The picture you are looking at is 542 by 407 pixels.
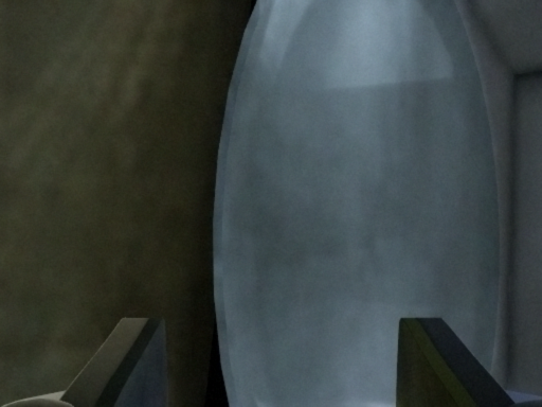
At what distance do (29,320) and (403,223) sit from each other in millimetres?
142

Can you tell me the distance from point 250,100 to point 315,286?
0.202 ft

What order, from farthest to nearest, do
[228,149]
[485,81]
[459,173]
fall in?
[485,81] > [459,173] > [228,149]

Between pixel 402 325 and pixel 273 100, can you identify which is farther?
pixel 273 100

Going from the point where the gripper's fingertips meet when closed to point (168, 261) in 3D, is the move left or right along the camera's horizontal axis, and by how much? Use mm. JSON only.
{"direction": "left", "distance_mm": 36}

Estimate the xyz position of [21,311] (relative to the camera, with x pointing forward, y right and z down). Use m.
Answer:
(0.147, -0.065, 0.028)

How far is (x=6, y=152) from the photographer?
145 mm

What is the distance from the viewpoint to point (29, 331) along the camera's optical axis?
0.149 meters

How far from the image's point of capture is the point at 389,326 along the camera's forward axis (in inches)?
8.35

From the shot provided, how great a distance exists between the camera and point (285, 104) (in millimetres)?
160

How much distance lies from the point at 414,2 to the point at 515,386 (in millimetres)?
254

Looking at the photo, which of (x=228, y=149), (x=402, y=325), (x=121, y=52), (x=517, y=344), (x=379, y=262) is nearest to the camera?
(x=402, y=325)

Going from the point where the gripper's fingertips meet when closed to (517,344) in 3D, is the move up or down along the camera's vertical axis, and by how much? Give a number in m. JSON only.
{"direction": "down", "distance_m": 0.060}

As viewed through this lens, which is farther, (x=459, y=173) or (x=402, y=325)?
(x=459, y=173)

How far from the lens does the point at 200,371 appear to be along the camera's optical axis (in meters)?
0.201

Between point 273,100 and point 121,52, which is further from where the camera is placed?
point 121,52

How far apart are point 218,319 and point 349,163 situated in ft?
0.276

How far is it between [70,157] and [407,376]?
11.0 cm

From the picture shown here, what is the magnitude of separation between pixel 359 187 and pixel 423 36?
95 mm

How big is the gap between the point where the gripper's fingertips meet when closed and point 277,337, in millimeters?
46

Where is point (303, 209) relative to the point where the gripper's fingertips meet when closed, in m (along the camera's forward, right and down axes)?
(0.058, 0.007, -0.030)

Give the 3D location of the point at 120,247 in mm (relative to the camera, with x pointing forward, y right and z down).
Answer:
(173, -46, 13)

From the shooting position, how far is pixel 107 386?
0.244 ft

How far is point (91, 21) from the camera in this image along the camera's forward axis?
16.7 centimetres

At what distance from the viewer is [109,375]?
3.05 inches

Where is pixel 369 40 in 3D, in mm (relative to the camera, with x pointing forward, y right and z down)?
(206, 36, -59)

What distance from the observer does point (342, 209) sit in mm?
185
